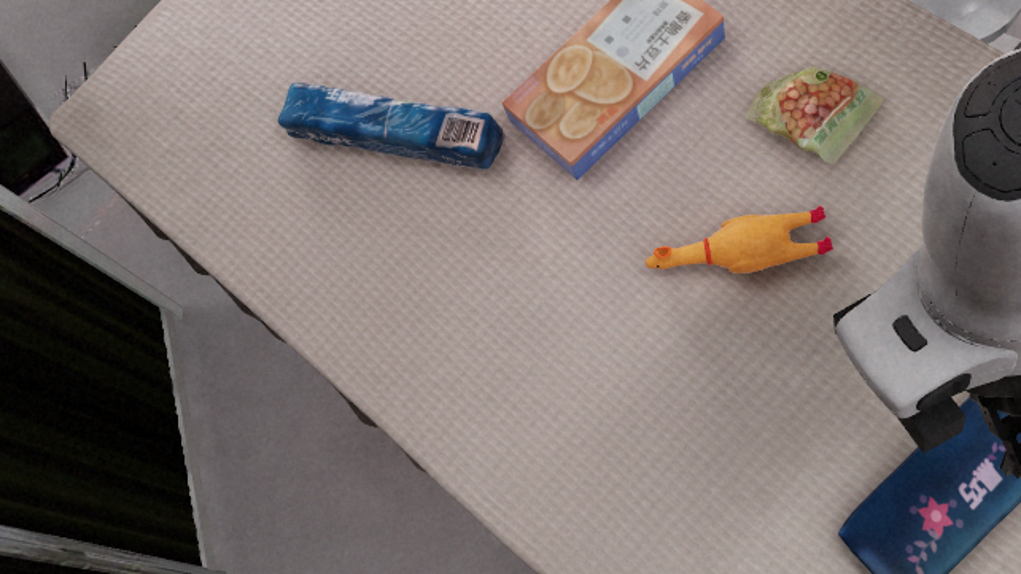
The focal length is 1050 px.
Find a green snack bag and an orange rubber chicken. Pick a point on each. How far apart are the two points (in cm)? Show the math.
Green snack bag: at (826, 104), depth ~ 93.0 cm
Orange rubber chicken: at (727, 245), depth ~ 89.2 cm
Offset across the image ~ 15.9 cm
Depth offset = 93.0 - 89.2 = 3.8 cm
Distance = sqrt(offset across the image**2 + depth offset**2) = sqrt(15.9**2 + 3.8**2) = 16.3 cm
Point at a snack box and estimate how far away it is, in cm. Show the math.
Position in the image: (617, 59)
Edge pixels: (579, 29), (653, 107)
Size in pixels = sqrt((653 - 579)**2 + (107 - 29)**2) = 108 px
Real size ~ 10.2 cm
Distance from the camera = focal length * real size / size in pixels = 1050 * 10.2 / 108 = 99.2 cm
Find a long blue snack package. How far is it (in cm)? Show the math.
Position in the image: (396, 127)
Edge pixels: (283, 108), (502, 143)
Size in pixels = sqrt((502 - 283)**2 + (143 - 108)**2) = 222 px
Real size ~ 21.9 cm
Distance from the camera = focal length * real size / size in pixels = 1050 * 21.9 / 222 = 103.6 cm
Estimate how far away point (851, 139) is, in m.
0.934
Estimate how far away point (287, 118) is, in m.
1.012
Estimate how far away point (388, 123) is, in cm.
98.8
